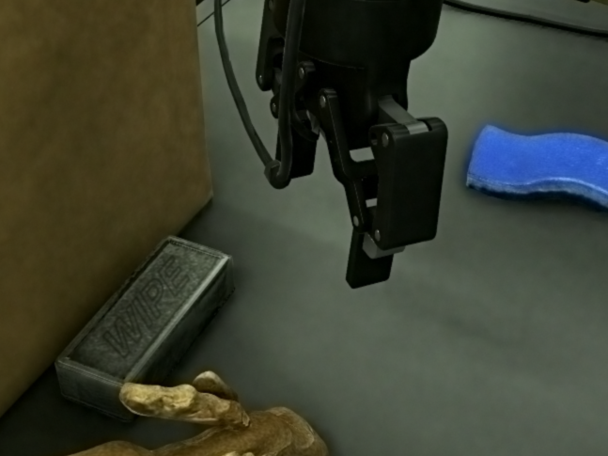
Say which is more distant from the camera: the gray duster at <116, 340> or the point at <221, 245>.
The point at <221, 245>.

What is the depth value of the point at <555, 41>? [millimeters] Say it as you would aloud.
Nine hundred twenty-two millimetres.

How much distance separates the camera from the point at <373, 400>? [millimeters] Say it as you would aloud.
Six hundred sixteen millimetres.

am i right that the point at <45, 453> is further from camera than the point at <323, 283>
No.

